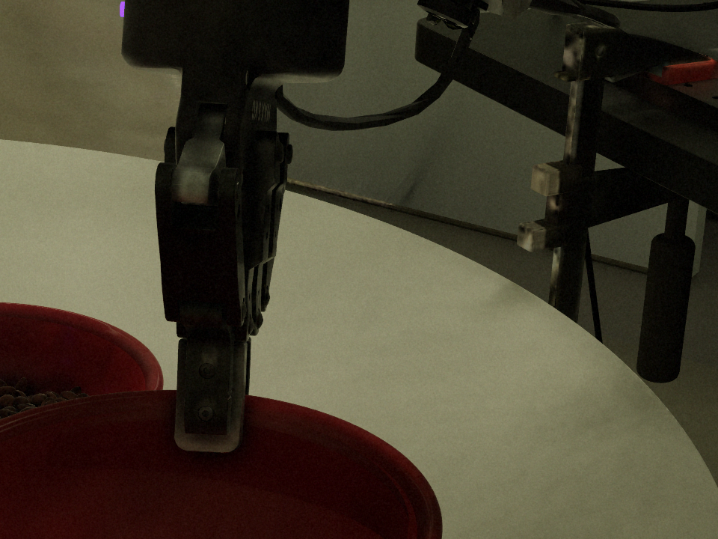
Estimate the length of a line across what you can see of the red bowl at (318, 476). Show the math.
True size ≈ 11.3 cm
Edge pixels: (77, 424), (400, 493)
Size in the image = √((400 - 77)² + (493 - 424)²) = 330 px
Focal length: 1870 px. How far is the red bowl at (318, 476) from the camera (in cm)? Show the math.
Distance = focal length · true size / size in the image = 1870 · 11.3 / 330 = 64.0 cm
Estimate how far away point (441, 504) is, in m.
0.812
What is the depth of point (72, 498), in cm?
62.2
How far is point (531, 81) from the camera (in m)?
1.093
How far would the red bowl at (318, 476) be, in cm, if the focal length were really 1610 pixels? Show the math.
Distance = focal length · true size / size in the image = 1610 · 11.3 / 330 = 55.1 cm
